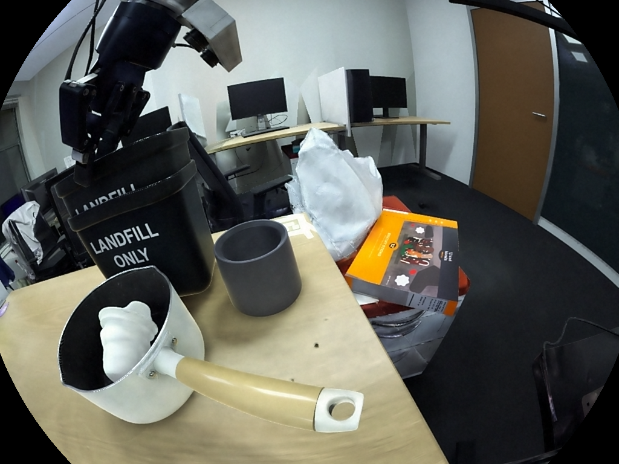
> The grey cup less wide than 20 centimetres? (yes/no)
Yes
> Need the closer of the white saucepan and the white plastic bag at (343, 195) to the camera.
The white saucepan
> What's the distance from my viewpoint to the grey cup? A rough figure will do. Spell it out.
Twenty-one centimetres
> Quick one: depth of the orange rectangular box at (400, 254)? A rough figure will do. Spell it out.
Fifty-three centimetres
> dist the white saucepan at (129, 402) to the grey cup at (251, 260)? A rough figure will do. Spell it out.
Eighteen centimetres
